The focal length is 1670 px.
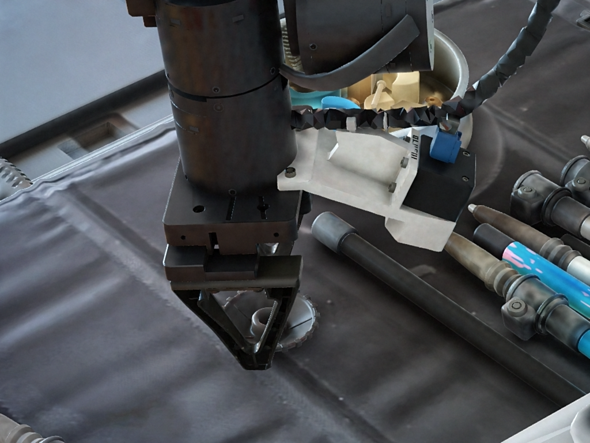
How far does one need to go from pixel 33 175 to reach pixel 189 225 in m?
0.414

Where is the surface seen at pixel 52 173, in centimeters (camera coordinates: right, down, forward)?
(-16.5, -3.2, 113.4)

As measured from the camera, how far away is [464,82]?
100.8cm

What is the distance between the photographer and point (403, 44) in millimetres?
734

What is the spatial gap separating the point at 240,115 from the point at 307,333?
0.482ft

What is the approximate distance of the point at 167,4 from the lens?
2.449 feet

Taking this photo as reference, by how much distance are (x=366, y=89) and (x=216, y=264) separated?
0.298 m

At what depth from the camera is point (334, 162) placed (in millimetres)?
813

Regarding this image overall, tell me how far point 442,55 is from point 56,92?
0.328 meters

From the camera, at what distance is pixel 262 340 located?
83.1 centimetres

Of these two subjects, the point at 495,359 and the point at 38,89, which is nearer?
the point at 495,359

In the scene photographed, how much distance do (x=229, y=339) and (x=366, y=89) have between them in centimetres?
27.4

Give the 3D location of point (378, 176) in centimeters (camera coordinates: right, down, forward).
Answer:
(4.1, -2.2, 81.6)

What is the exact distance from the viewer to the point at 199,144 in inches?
31.00

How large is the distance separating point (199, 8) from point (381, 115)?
0.370 feet

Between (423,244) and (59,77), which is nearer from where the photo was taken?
(423,244)

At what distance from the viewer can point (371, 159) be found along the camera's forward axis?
2.657 feet

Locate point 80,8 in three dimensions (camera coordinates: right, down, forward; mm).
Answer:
(-172, -171, 1342)

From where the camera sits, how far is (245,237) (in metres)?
0.787

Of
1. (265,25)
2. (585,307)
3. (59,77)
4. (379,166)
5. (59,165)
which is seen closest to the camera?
(265,25)

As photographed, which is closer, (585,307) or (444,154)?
(444,154)

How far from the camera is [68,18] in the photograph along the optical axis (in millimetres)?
1331

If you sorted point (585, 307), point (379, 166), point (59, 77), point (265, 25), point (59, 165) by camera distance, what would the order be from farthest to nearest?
point (59, 77)
point (59, 165)
point (585, 307)
point (379, 166)
point (265, 25)
